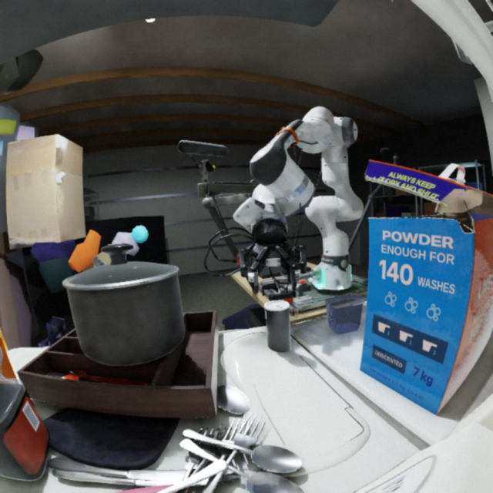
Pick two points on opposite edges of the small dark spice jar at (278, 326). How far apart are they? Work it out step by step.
Actual size ~ 4.1 cm
Edge pixels: (266, 327), (290, 326)
Apparent size = sqrt((290 - 266)**2 + (327 - 326)**2) = 24 px
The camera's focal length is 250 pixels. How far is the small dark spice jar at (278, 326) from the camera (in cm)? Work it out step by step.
Distance from the camera = focal length * actual size / apparent size = 250 * 4.1 / 24 = 42.7 cm
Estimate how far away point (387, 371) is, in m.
0.297
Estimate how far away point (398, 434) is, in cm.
20.0
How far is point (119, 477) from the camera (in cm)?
15.6
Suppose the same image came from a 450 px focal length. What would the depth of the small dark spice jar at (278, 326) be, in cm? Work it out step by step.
Distance from the camera = focal length * actual size / apparent size = 450 * 4.1 / 24 = 76.9 cm
